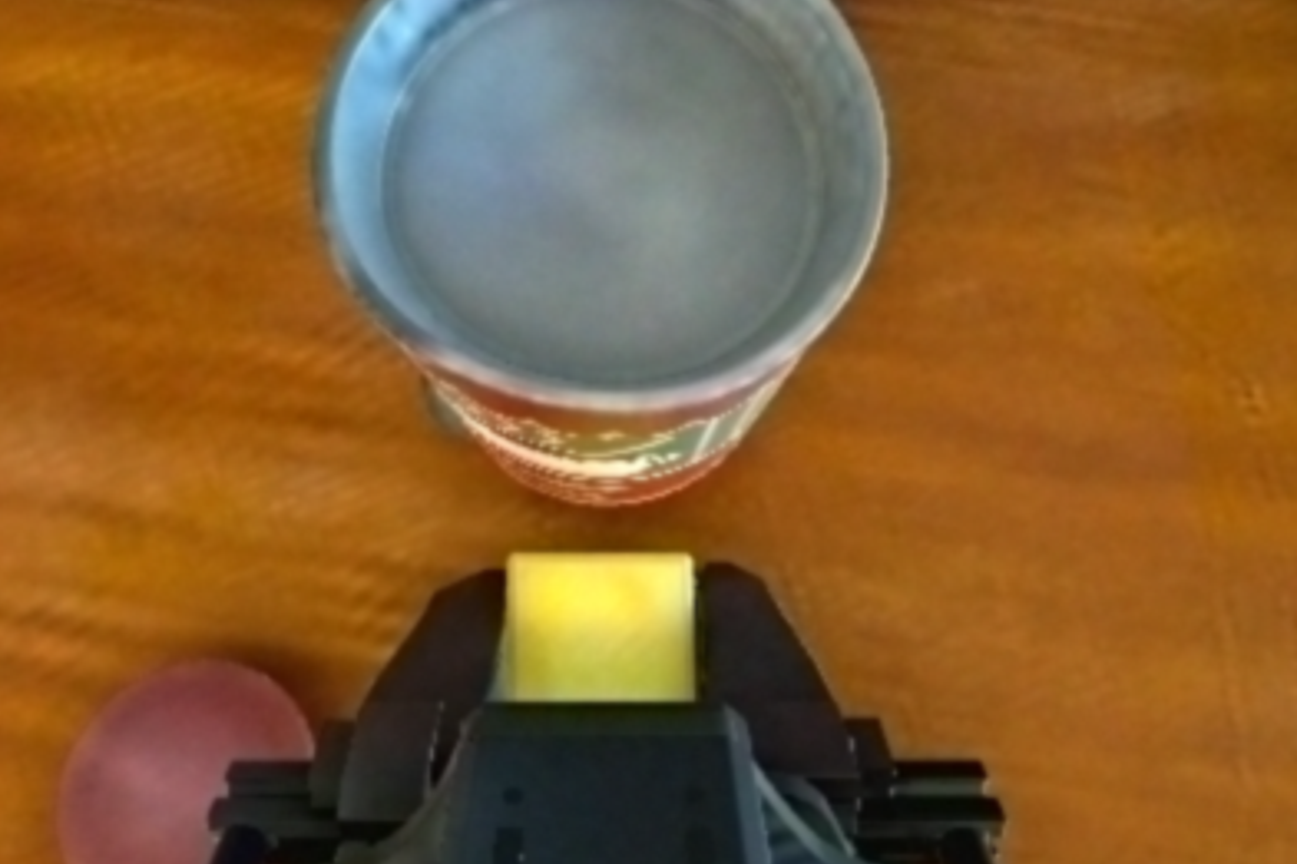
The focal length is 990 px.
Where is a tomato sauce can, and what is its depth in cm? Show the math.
Pixel: (590, 302)
Endpoints: (367, 3), (810, 341)
Apparent size = √((810 - 367)² + (341 - 3)²) = 557 px
True size ≈ 6.8 cm
Distance = focal length · true size / apparent size = 990 · 6.8 / 557 = 12.1 cm
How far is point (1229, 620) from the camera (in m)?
0.18
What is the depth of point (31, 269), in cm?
20.0
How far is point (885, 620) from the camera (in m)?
0.18
